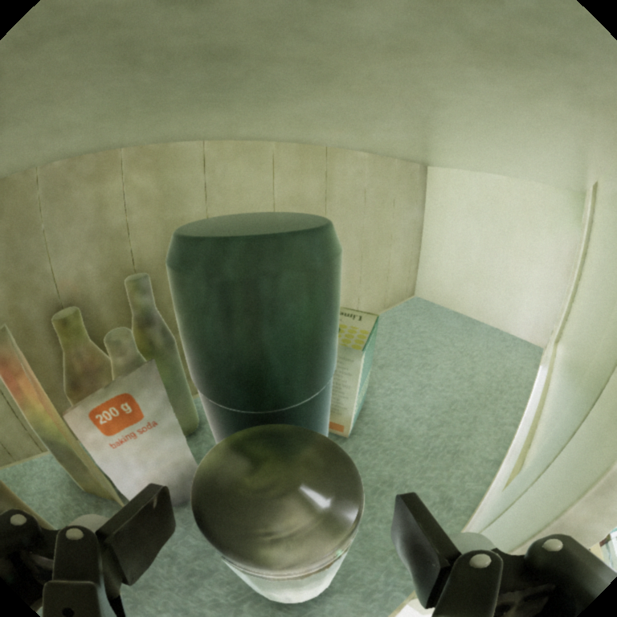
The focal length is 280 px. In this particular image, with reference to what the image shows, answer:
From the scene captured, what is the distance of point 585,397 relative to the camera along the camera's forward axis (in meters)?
0.077

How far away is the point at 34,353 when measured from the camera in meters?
0.174

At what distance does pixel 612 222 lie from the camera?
11.8 cm

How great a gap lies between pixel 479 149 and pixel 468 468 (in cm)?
30.4

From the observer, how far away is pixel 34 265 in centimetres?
15.8

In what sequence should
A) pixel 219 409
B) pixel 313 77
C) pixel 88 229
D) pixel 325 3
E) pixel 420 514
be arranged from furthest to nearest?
pixel 88 229 → pixel 219 409 → pixel 313 77 → pixel 420 514 → pixel 325 3

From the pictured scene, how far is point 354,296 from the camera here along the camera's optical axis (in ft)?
1.490

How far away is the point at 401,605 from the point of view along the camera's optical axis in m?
0.109

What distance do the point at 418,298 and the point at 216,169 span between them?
485 mm

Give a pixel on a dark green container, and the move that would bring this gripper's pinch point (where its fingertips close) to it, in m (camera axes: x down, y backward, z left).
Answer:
[282, 356], offset (-0.056, -0.024, 0.001)

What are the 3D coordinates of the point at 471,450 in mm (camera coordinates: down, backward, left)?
(147, -232, -170)

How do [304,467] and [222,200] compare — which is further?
[222,200]

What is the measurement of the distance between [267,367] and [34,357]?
0.831 ft

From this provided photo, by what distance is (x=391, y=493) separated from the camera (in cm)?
20.2

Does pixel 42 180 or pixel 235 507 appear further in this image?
pixel 42 180

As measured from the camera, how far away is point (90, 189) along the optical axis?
0.568ft

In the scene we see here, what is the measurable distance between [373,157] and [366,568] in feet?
1.579

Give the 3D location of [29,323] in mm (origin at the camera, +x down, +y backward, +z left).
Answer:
(13, -166, 253)

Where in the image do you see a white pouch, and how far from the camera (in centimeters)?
[140,417], 14.2 centimeters
